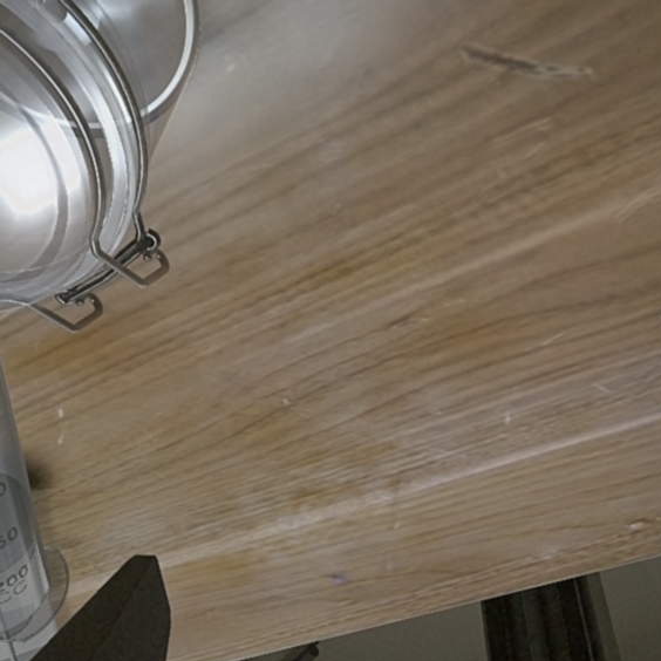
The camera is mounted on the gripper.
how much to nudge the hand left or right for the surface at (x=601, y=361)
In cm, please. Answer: right by 7.7 cm
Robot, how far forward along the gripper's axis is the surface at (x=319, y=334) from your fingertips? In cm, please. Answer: 17.2 cm
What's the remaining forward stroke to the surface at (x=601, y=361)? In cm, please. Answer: 17.4 cm
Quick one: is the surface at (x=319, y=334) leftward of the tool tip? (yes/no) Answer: yes
